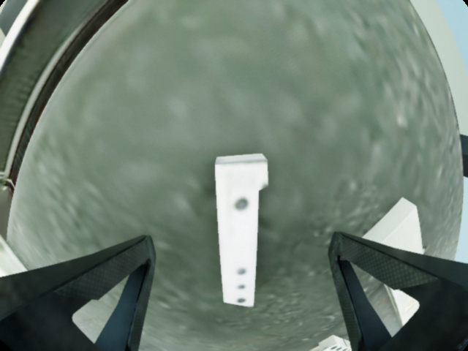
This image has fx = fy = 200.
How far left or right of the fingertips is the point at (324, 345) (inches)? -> Right 3.6 inches.
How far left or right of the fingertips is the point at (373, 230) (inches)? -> Right 3.2 inches.
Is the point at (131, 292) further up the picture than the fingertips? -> No.
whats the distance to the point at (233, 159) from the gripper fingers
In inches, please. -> 1.7 inches.
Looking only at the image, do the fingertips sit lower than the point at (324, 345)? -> No.
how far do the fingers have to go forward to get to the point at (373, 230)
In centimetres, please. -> 1.3 centimetres.
